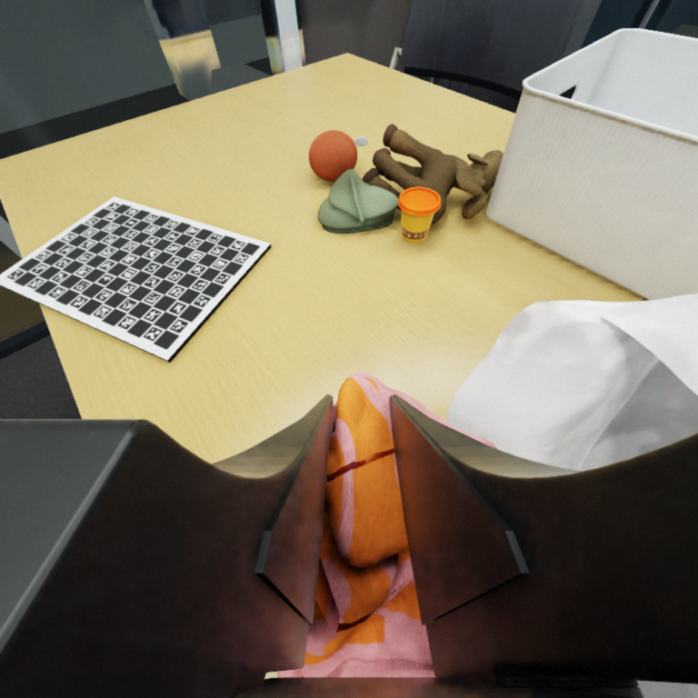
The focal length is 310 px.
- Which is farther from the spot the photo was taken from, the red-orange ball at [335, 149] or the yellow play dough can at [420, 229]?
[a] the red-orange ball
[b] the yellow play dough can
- a
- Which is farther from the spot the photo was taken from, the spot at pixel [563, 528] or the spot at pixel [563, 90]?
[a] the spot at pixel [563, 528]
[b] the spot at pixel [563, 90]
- b
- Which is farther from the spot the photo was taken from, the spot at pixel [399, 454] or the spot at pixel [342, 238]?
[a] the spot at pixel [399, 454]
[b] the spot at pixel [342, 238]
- b
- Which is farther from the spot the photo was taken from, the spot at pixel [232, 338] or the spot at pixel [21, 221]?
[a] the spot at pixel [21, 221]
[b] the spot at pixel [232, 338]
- a
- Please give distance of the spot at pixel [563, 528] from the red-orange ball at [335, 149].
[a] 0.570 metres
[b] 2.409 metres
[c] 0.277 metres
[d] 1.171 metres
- a
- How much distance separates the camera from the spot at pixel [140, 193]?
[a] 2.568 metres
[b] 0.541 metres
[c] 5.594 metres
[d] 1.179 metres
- b
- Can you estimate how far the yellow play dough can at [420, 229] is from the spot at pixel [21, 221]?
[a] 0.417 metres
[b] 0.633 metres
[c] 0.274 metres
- b
